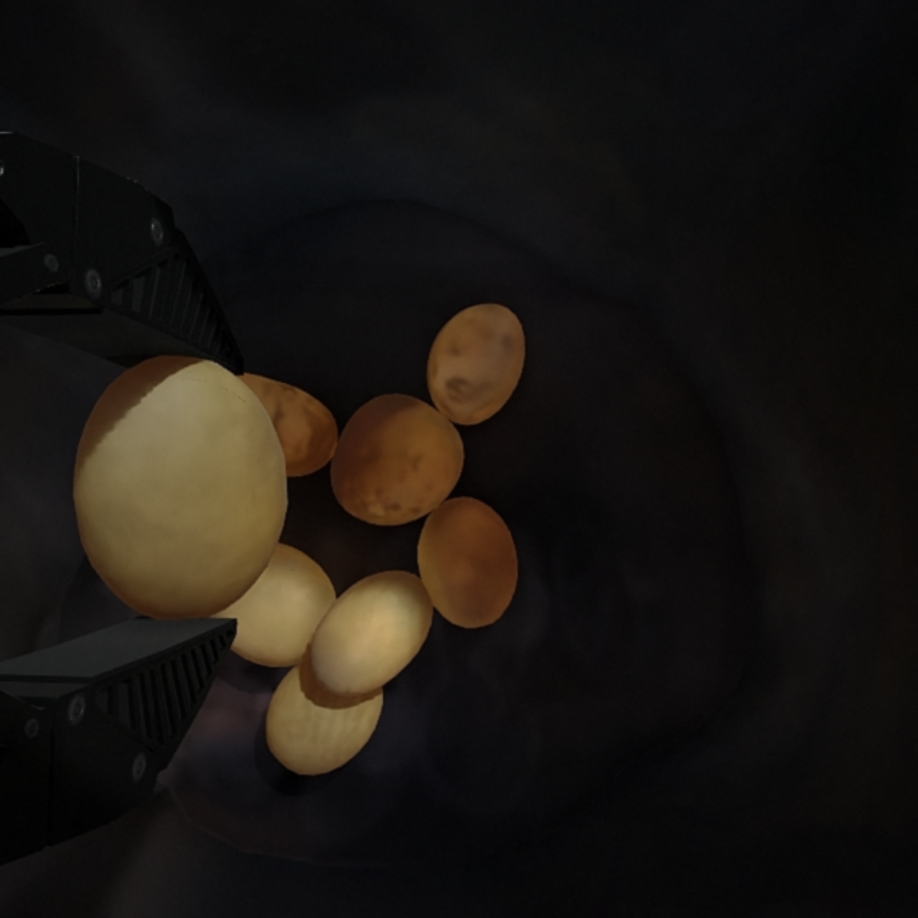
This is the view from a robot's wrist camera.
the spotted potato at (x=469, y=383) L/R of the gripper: right
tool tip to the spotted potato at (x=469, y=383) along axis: 0.086 m
